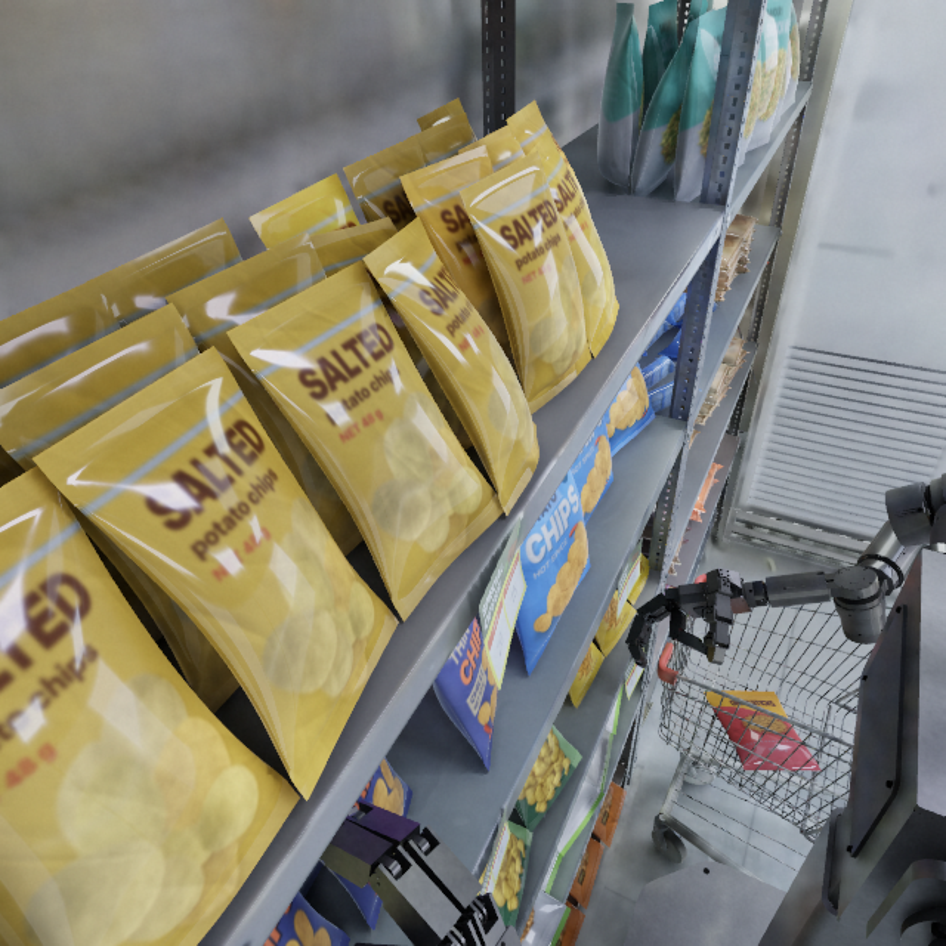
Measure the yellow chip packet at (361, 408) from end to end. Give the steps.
Actual span ≈ 19.5 cm
Opposite edges: (293, 297), (455, 559)
Span in the image = √((455 − 293)² + (559 − 297)²) = 308 px
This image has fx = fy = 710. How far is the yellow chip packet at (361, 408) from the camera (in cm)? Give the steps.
Distance from the camera = focal length × actual span / span in the image = 710 × 19.5 / 308 = 45.0 cm
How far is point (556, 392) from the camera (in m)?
0.64
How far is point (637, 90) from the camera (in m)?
1.06
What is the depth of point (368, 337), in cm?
43.2
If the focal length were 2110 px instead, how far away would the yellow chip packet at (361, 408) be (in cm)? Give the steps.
Distance from the camera = focal length × actual span / span in the image = 2110 × 19.5 / 308 = 133.6 cm
